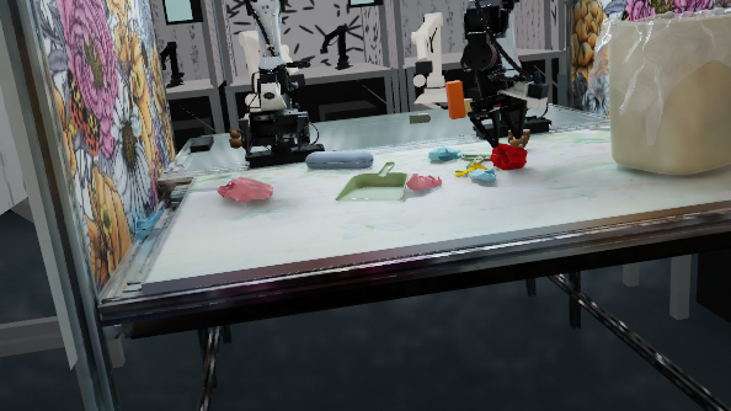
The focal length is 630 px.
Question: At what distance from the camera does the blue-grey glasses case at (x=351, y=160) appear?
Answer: 4.7 feet

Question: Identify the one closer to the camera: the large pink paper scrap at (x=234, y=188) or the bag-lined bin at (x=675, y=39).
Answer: the bag-lined bin

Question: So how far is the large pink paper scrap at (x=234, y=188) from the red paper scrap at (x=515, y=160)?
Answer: 1.8 feet

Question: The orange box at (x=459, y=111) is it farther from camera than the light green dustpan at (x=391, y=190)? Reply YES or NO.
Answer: YES

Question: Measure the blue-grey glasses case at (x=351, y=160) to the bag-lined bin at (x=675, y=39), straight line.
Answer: 2.3 feet

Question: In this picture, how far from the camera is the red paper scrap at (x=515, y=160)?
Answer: 4.2 feet

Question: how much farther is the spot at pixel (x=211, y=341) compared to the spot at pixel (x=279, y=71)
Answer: 2.4 feet

